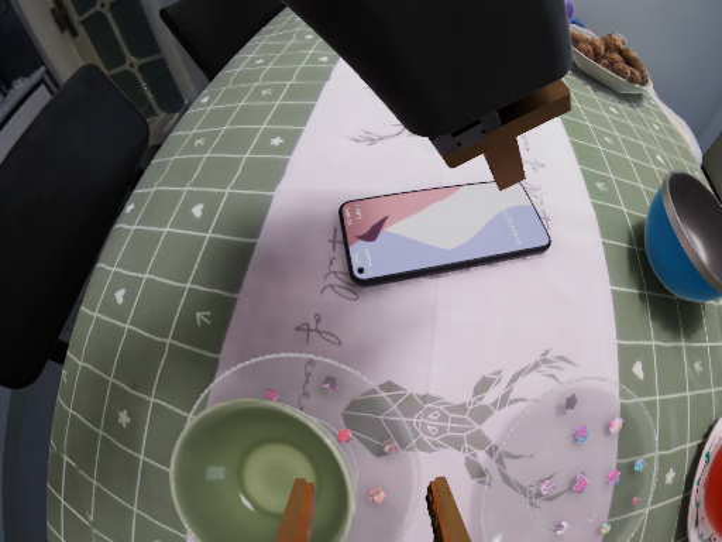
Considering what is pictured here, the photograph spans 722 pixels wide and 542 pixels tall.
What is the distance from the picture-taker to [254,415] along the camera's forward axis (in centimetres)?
15.1

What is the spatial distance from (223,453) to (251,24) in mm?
743

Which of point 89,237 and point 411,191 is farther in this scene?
point 89,237

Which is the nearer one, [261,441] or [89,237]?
[261,441]

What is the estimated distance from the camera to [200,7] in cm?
37.9

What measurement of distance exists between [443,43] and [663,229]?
26.3cm

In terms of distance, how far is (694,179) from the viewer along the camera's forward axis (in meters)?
0.171

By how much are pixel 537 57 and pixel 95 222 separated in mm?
469

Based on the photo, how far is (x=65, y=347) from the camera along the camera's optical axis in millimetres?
270

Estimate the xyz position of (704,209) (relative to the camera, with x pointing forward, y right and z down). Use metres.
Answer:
(0.176, 0.346, -0.062)

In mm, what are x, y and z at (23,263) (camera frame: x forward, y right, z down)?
(214, -392, -9)

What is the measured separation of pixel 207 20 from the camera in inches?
15.75

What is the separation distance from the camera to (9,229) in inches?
7.65

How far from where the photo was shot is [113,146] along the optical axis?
12.38 inches

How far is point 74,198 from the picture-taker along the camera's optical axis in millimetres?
277

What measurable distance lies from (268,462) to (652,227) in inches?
13.22

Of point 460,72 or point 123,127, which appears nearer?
point 460,72
